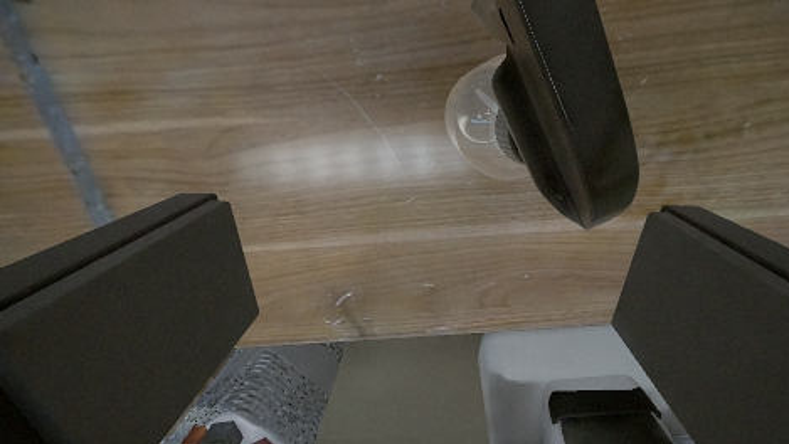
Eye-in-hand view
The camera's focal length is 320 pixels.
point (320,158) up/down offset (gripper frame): 0.9 in down
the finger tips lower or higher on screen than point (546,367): Higher
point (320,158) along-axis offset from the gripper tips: 8.0 in
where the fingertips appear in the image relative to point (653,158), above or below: Below
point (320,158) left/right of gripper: Left
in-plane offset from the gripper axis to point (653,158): 6.9 in to the right / 0.9 in down
